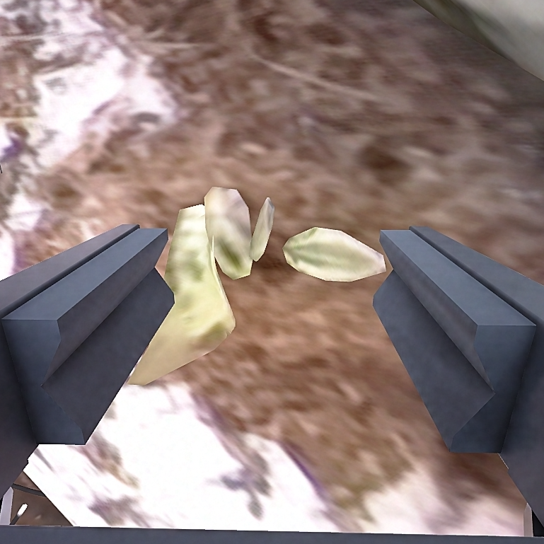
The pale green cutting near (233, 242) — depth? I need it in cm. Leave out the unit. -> 19.4
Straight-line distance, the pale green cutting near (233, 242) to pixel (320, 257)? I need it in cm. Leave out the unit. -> 4.5
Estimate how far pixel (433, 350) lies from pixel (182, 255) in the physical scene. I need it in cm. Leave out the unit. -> 15.5
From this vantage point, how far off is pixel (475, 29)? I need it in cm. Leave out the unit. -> 15.3
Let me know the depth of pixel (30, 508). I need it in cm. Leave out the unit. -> 74.3
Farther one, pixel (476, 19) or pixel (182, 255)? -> pixel (182, 255)
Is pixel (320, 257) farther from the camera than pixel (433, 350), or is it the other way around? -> pixel (320, 257)
